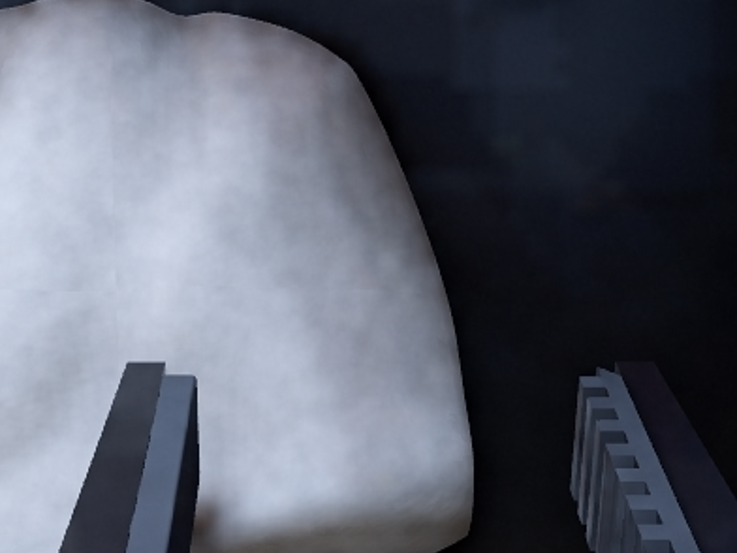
11 centimetres: is the point at (598, 281) farther than that from the camera? Reply YES or NO.

YES

Find which of the point at (519, 183) and the point at (145, 275) lies farther from the camera. Reply in plain English.

The point at (519, 183), I'd say.

The point at (344, 531) to the point at (628, 241), how far? Reply in plain English.

Best guess: 5.3 centimetres.

The point at (145, 275) from the point at (380, 76), distance? Reply in plain English.

Around 4.4 centimetres, point to point.

The point at (378, 333) is less than 8.7 centimetres from camera, true? Reply YES or NO.

NO

